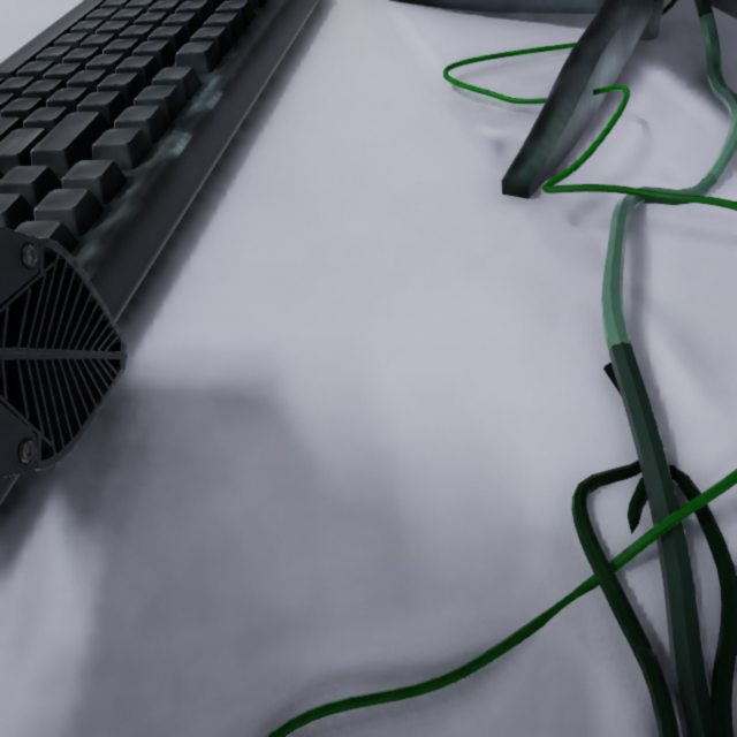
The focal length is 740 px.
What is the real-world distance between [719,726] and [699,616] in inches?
0.90

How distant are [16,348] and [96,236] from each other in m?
0.096

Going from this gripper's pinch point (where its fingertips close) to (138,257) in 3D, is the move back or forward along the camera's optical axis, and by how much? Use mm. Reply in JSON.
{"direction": "forward", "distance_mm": 46}

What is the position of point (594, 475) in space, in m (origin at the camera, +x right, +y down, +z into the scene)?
(0.050, 0.024, 0.166)

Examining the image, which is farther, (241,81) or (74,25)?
(74,25)

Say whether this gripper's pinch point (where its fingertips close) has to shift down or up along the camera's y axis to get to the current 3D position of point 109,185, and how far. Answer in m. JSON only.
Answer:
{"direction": "up", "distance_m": 0.057}

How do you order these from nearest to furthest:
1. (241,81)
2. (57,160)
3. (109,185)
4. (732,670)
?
(732,670), (109,185), (57,160), (241,81)

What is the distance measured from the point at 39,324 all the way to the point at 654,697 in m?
0.133

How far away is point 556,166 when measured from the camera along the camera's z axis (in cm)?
27.2

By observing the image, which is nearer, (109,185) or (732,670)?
(732,670)

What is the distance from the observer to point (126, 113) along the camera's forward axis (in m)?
0.281

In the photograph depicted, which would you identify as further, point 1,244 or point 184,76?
point 184,76

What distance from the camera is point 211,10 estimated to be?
15.23 inches

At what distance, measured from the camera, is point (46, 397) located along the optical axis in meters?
0.156

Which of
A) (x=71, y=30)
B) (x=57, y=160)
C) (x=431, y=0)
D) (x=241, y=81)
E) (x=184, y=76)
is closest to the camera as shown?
(x=57, y=160)

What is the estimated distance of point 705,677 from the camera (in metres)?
0.130

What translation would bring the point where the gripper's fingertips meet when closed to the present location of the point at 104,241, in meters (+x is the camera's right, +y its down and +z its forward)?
(-0.006, -0.035, 0.033)

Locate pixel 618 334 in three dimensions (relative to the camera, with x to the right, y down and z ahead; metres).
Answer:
(0.061, -0.008, 0.181)

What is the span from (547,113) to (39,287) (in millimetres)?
194

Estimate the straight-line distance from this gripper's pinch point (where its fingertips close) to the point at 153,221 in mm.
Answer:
72

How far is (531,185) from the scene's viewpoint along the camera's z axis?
0.257m

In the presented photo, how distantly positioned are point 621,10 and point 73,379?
268 mm

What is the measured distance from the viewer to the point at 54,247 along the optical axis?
156 millimetres

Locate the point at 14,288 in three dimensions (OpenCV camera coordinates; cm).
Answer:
(-6.8, -1.5, 14.3)

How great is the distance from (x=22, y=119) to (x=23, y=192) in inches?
3.09

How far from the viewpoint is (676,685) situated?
0.131 metres

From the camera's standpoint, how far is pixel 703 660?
132 mm
